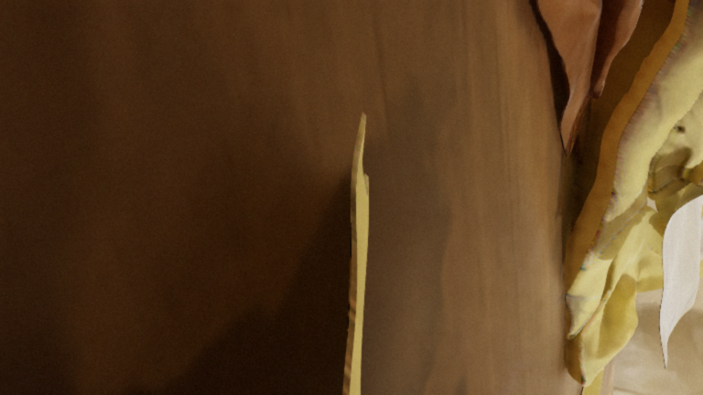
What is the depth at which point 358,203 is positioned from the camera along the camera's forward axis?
0.123 metres

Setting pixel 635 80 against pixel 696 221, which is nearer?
pixel 635 80

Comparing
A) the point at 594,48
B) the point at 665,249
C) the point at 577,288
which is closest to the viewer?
the point at 594,48

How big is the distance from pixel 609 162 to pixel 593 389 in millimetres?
301

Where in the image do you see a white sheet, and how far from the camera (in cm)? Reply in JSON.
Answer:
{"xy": [681, 297], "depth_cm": 40.6}

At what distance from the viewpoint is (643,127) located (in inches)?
13.68

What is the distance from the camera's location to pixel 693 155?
346 millimetres

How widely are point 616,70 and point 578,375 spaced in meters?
0.197

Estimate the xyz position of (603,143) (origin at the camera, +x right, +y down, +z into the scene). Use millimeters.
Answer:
(134, -29, 372)

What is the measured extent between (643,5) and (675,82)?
0.282ft

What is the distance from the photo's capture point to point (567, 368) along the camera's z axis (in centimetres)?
47.1

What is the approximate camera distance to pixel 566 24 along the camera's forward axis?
0.308 metres

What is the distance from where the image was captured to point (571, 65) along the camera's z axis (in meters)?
0.329

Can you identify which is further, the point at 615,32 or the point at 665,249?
the point at 665,249

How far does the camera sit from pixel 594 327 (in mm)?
448

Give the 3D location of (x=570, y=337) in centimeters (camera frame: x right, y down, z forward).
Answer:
(14.3, 9.2, 45.6)

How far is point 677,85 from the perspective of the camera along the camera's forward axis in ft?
1.076

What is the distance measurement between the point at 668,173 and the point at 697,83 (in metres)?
0.056

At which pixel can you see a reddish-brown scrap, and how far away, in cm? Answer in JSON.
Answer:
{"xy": [573, 26], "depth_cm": 31.2}
